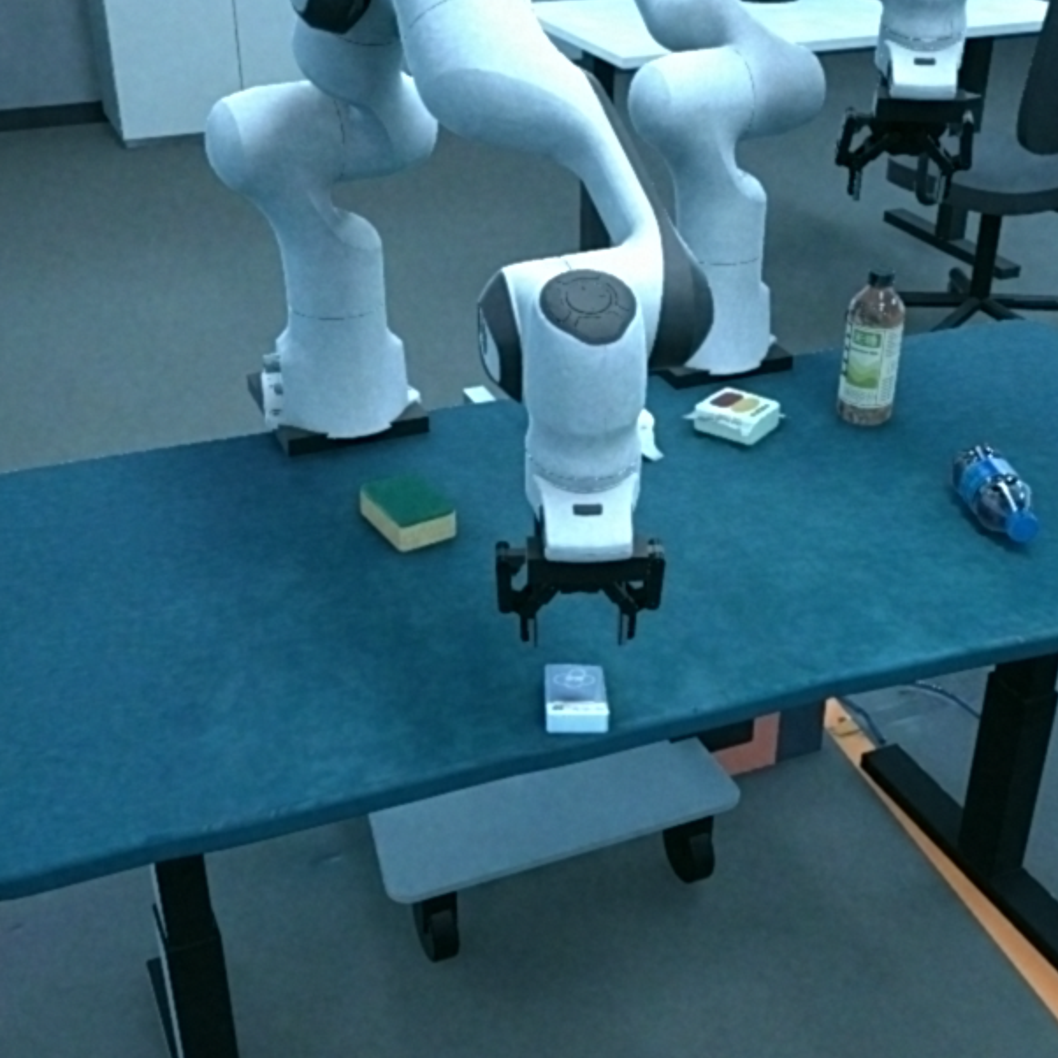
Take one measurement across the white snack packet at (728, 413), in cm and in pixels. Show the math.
Physical size ≈ 9.7 cm
Endpoints: (698, 404), (775, 427)
Size in pixels = √((775 - 698)² + (427 - 404)²) = 80 px
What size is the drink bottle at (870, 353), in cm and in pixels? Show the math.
Physical size ≈ 16.8 cm
Endpoints: (862, 425), (879, 288)
Size in pixels = √((879 - 862)² + (425 - 288)²) = 138 px
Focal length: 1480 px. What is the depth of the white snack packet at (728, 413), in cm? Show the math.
Depth = focal length · physical size / size in pixels = 1480 · 9.7 / 80 = 179.4 cm
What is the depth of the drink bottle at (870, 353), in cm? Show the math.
Depth = focal length · physical size / size in pixels = 1480 · 16.8 / 138 = 180.2 cm
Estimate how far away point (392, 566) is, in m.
1.501
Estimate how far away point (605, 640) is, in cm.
138.9
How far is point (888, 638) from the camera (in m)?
1.395
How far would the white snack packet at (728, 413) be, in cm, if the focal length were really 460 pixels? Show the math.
Depth = focal length · physical size / size in pixels = 460 · 9.7 / 80 = 55.8 cm
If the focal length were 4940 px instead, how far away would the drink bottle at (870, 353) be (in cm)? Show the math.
Depth = focal length · physical size / size in pixels = 4940 · 16.8 / 138 = 601.4 cm
